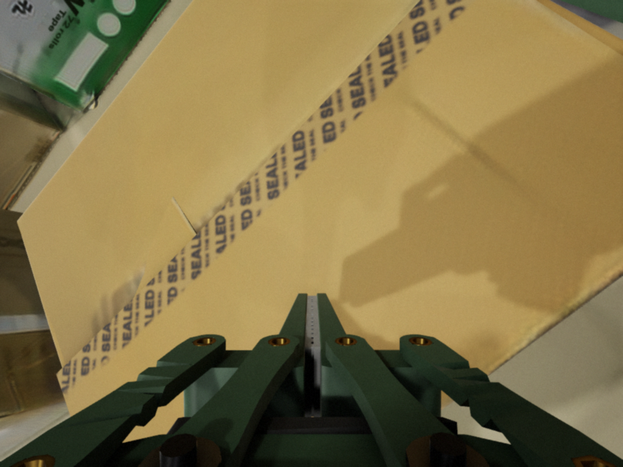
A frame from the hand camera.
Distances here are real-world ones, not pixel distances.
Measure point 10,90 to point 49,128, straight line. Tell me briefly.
Estimated: 97 mm.
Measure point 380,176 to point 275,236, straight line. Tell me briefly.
Estimated: 77 mm.
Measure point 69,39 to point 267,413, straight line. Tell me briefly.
Estimated: 645 mm.
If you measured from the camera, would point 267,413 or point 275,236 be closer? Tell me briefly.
Point 267,413, it seems.
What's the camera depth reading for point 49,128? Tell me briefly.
Looks like 588 mm.
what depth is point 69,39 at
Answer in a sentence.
That's 497 mm.
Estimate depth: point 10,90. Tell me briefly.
586 mm.
